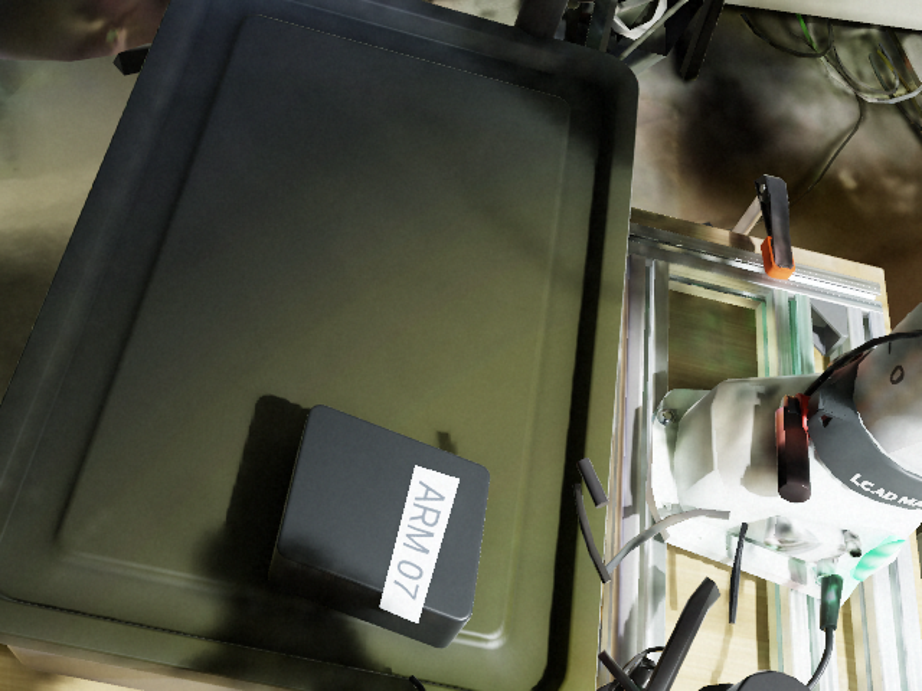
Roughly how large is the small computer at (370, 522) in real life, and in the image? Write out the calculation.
Real size: about 11.8 cm
Endpoints: (288, 491), (478, 563)
Apparent size = sqrt((478 - 288)^2 + (563 - 491)^2) = 203 px
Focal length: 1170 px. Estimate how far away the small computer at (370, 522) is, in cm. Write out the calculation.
Distance = focal length * real size / apparent size = 1170 * 11.8 / 203 = 68.0 cm
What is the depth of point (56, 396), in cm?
73.5
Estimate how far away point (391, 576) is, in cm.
66.2
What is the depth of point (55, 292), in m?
0.75
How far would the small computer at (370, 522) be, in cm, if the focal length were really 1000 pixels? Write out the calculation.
Distance = focal length * real size / apparent size = 1000 * 11.8 / 203 = 58.1 cm
